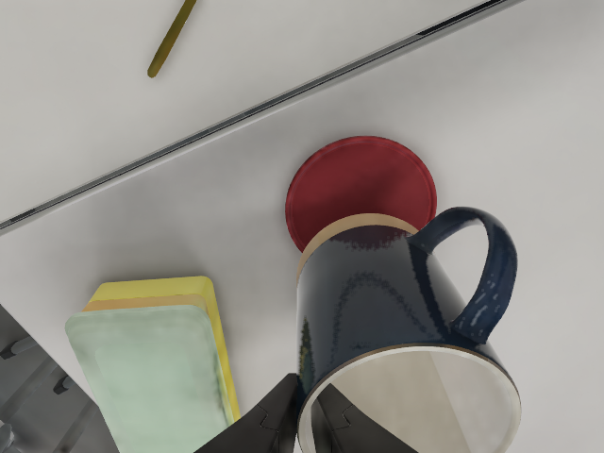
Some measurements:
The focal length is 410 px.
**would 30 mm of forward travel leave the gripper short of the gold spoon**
Yep

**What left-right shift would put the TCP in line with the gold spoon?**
73 mm to the left

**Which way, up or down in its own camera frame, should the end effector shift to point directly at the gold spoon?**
Up

